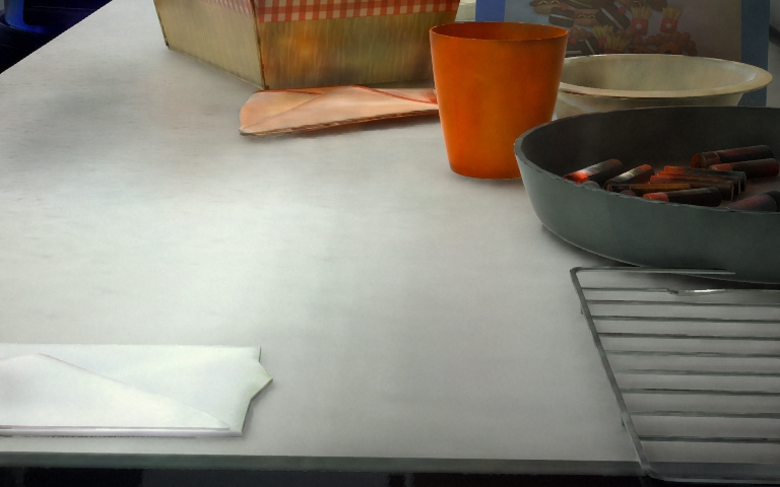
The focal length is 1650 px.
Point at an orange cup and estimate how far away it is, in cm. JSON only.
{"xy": [501, 80], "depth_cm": 89.4}
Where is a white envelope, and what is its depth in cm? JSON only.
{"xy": [60, 391], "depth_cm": 57.6}
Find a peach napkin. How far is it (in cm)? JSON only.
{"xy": [287, 103], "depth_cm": 111.1}
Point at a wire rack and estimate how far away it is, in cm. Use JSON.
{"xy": [647, 469], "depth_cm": 51.0}
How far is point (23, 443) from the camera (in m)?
0.549
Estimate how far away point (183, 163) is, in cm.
95.8
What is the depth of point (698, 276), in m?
0.735
